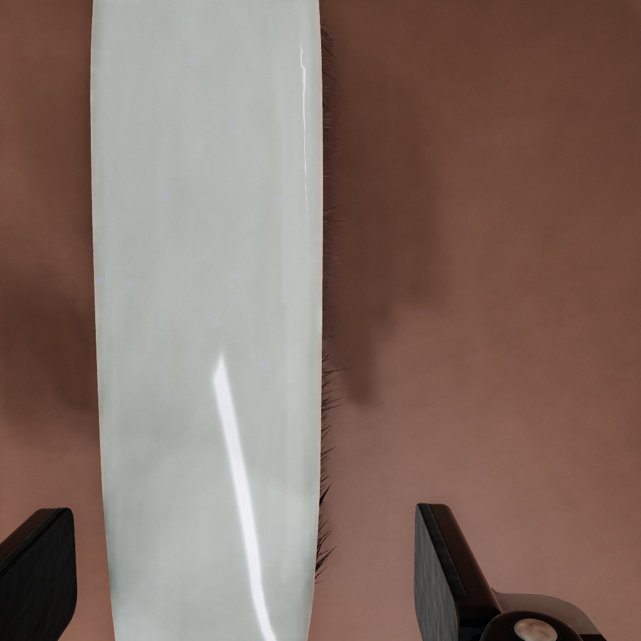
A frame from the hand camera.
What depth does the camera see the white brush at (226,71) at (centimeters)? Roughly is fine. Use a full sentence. The distance from the camera to the white brush at (226,71) is 10 cm.
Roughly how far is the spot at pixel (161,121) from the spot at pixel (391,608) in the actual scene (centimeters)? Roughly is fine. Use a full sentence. The direct distance between the spot at pixel (161,121) and the spot at pixel (391,608) works out to 14 cm.
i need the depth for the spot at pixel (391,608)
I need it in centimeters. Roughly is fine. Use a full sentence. From the viewpoint of this photo, the spot at pixel (391,608) is 17 cm away.
